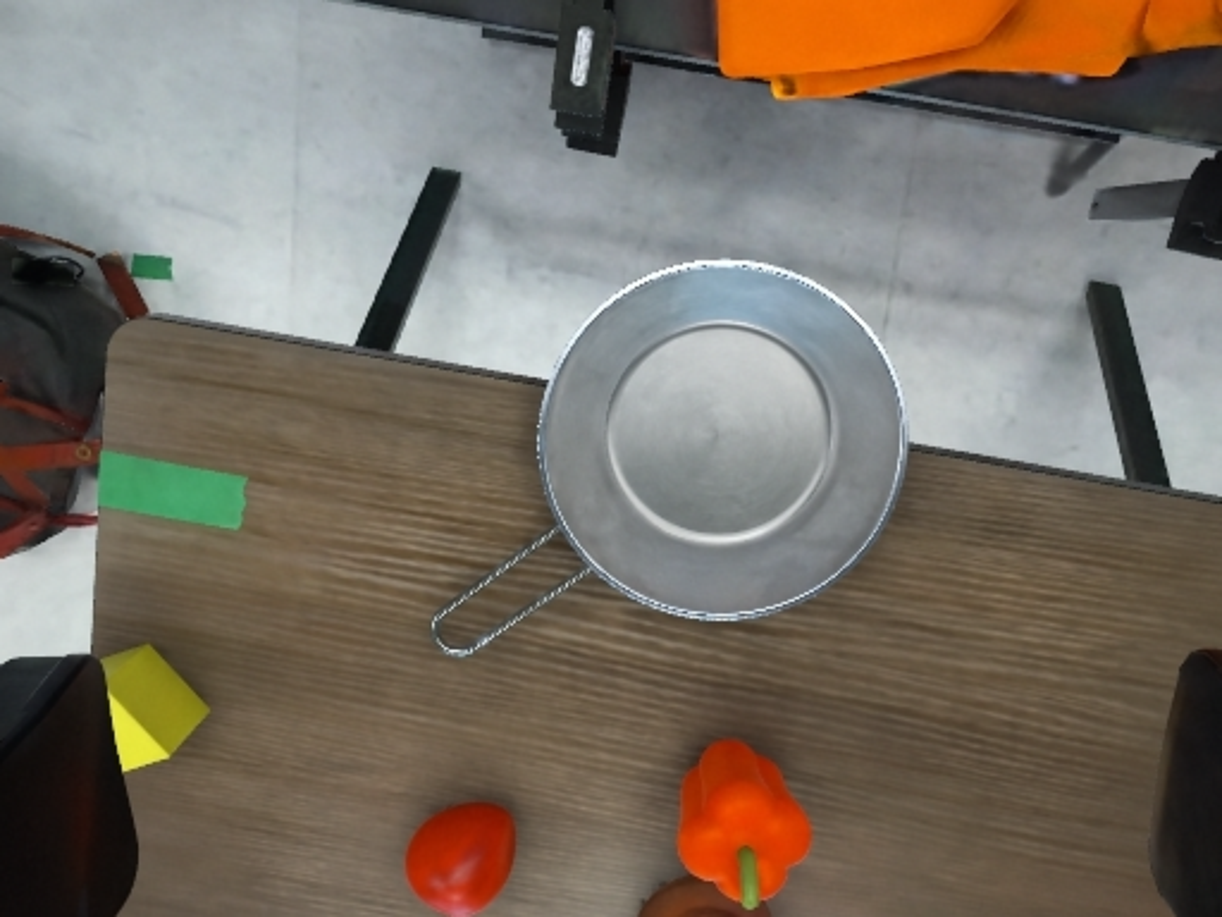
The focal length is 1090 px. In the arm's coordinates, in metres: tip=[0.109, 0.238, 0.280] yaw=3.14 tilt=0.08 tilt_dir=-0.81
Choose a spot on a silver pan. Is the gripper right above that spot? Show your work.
Silver pan: pixel (733, 426)
Spot straight below the gripper: (663, 312)
Gap right in the image ≈ 0.028 m
Gap up in the image ≈ -0.045 m
Image right, in the arm's axes = (cos(yaw), sin(yaw)) = (cos(3.14), sin(3.14)) = (-1.000, 0.002)
Image up, in the arm's axes = (-sin(yaw), cos(yaw)) = (-0.002, -1.000)
Move = gap right × image right + gap up × image up = 0.028 × (-1.000, 0.002) + (-0.045) × (-0.002, -1.000) = (-0.028, 0.045) m
Target = tip + move = (0.109, 0.238) + (-0.028, 0.045) = (0.081, 0.283) m
Length of the move = √((-0.028)² + 0.045²) = 0.053 m
Lined up (within 0.02 m)? 0.053 ≥ 0.02, so no
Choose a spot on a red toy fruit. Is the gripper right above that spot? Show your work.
Red toy fruit: pixel (454, 858)
Spot straight below the gripper: (663, 312)
Gap right in the image ≈ -0.082 m
Gap up in the image ≈ -0.217 m
Image right, in the arm's axes = (cos(yaw), sin(yaw)) = (cos(3.14), sin(3.14)) = (-1.000, 0.002)
Image up, in the arm's axes = (-sin(yaw), cos(yaw)) = (-0.002, -1.000)
Move = gap right × image right + gap up × image up = -0.082 × (-1.000, 0.002) + (-0.217) × (-0.002, -1.000) = (0.082, 0.217) m
Target = tip + move = (0.109, 0.238) + (0.082, 0.217) = (0.191, 0.455) m
Length of the move = √(0.082² + 0.217²) = 0.232 m
Lined up (within 0.02 m)? 0.232 ≥ 0.02, so no
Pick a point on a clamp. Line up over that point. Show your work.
Clamp: pixel (583, 37)
Spot straight below the gripper: (663, 312)
Gap right in the image ≈ -0.027 m
Gap up in the image ≈ 0.092 m
Image right, in the arm's axes = (cos(yaw), sin(yaw)) = (cos(3.14), sin(3.14)) = (-1.000, 0.002)
Image up, in the arm's axes = (-sin(yaw), cos(yaw)) = (-0.002, -1.000)
Move = gap right × image right + gap up × image up = -0.027 × (-1.000, 0.002) + 0.092 × (-0.002, -1.000) = (0.027, -0.092) m
Target = tip + move = (0.109, 0.238) + (0.027, -0.092) = (0.136, 0.146) m
Length of the move = √(0.027² + (-0.092)²) = 0.096 m
Lined up to begin with (within 0.02 m)? 0.096 ≥ 0.02, so no
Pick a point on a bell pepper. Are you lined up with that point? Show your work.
Bell pepper: pixel (724, 848)
Spot straight below the gripper: (663, 312)
Gap right in the image ≈ 0.025 m
Gap up in the image ≈ -0.194 m
Image right, in the arm's axes = (cos(yaw), sin(yaw)) = (cos(3.14), sin(3.14)) = (-1.000, 0.002)
Image up, in the arm's axes = (-sin(yaw), cos(yaw)) = (-0.002, -1.000)
Move = gap right × image right + gap up × image up = 0.025 × (-1.000, 0.002) + (-0.194) × (-0.002, -1.000) = (-0.025, 0.194) m
Target = tip + move = (0.109, 0.238) + (-0.025, 0.194) = (0.084, 0.432) m
Length of the move = √((-0.025)² + 0.194²) = 0.196 m
Lined up (within 0.02 m)? 0.196 ≥ 0.02, so no
